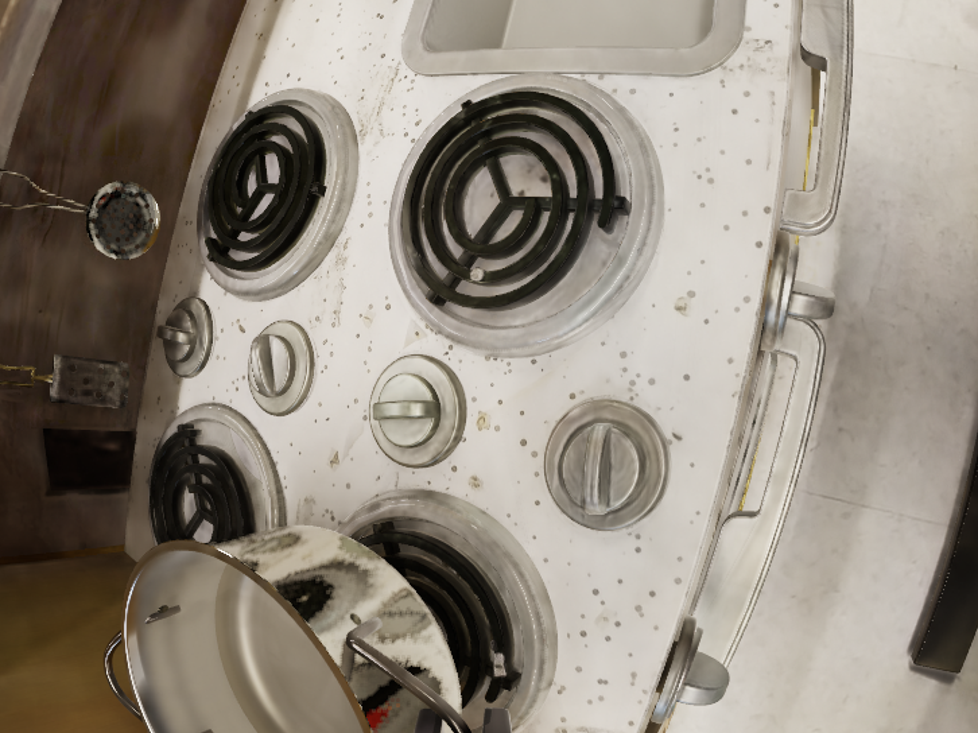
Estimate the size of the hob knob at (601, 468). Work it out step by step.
Real span ≈ 3.5 cm
Edges: (571, 499), (633, 438)
Span in the image = √((633 − 571)² + (499 − 438)²) = 87 px
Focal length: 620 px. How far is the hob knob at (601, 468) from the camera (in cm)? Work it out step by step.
Distance = focal length × real span ÷ span in the image = 620 × 3.5 ÷ 87 = 24.9 cm
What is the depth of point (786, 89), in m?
0.223
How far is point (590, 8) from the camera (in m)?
0.341
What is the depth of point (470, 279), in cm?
26.5
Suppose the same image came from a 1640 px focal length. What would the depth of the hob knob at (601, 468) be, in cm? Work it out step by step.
Distance = focal length × real span ÷ span in the image = 1640 × 3.5 ÷ 87 = 66.0 cm
